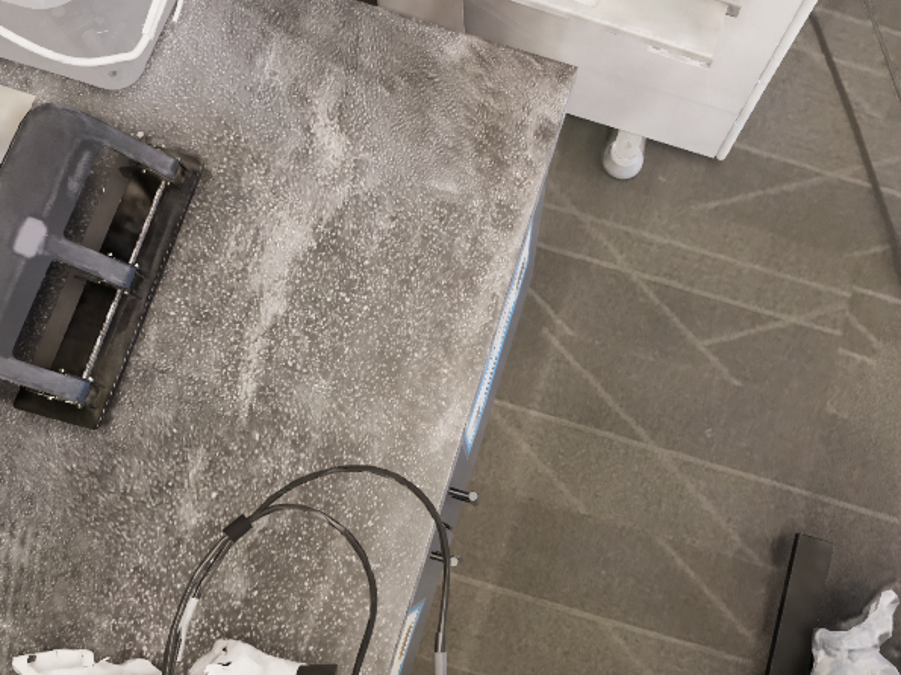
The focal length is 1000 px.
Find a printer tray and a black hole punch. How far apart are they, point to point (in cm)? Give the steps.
Printer tray: at (686, 32), depth: about 98.1 cm
Black hole punch: at (137, 217), depth: about 90.8 cm
Gap across the image: about 54.1 cm
Depth gap = 98.1 - 90.8 = 7.3 cm
Straight-line distance = sqrt(gap across the image^2 + depth gap^2) = sqrt(54.1^2 + 7.3^2) = 54.6 cm
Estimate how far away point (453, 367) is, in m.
0.945
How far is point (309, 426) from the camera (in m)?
0.920
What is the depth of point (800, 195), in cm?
194.7
